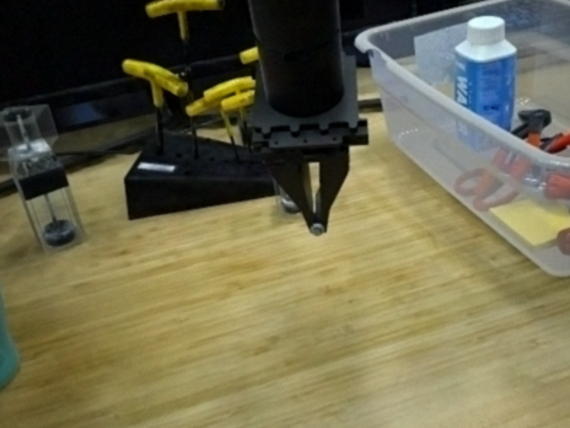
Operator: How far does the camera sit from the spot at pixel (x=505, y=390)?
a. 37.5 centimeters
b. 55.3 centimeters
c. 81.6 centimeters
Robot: b
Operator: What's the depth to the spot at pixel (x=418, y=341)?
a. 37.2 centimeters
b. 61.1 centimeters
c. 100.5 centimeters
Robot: b
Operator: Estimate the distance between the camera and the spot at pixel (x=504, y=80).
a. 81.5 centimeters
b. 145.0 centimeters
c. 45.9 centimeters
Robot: a
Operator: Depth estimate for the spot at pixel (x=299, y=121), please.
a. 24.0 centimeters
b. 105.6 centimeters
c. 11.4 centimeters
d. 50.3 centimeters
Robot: d
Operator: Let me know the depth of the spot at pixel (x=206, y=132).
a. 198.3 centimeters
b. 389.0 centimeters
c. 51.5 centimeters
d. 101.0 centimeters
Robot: d
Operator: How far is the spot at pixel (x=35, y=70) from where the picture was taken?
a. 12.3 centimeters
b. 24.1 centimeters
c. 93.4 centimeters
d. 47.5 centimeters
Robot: c
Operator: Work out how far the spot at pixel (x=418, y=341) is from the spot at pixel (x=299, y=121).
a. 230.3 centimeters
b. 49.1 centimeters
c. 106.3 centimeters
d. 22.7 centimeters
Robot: d
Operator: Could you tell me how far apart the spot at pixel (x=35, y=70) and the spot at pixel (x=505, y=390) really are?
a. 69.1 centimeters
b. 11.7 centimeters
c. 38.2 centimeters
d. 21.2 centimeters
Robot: a
